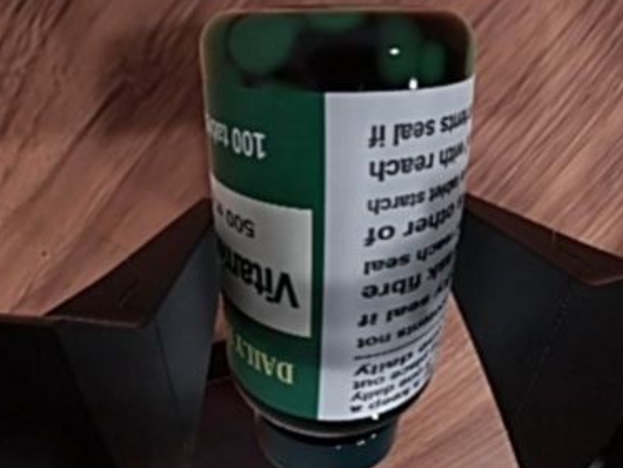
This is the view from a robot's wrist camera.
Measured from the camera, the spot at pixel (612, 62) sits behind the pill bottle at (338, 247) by 2.9 inches.
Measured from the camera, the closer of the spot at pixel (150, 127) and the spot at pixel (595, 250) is the spot at pixel (595, 250).
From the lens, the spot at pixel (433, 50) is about 2.5 inches away.
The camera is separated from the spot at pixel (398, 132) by 2.6 inches.
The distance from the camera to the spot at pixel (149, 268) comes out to 2.8 inches.
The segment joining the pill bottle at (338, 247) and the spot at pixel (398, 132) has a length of 0.8 inches.
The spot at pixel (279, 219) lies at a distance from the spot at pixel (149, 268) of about 0.8 inches.
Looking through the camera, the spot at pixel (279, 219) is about 2.9 inches away.
